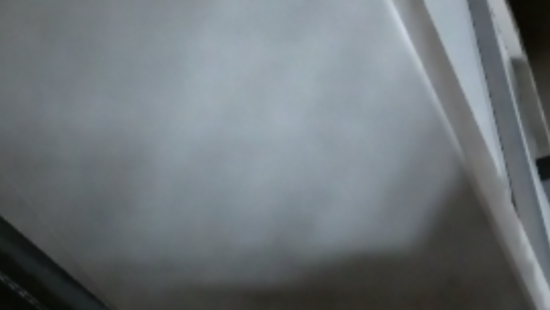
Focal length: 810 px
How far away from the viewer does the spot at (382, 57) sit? ~5.8cm
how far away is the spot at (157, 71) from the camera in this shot ~6.0cm
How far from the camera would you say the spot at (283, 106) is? ~6.2cm
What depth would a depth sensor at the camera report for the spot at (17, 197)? ~7.0cm
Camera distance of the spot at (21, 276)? ~7.3cm
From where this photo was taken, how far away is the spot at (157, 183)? ~6.9cm
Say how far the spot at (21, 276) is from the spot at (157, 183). ~1.5cm
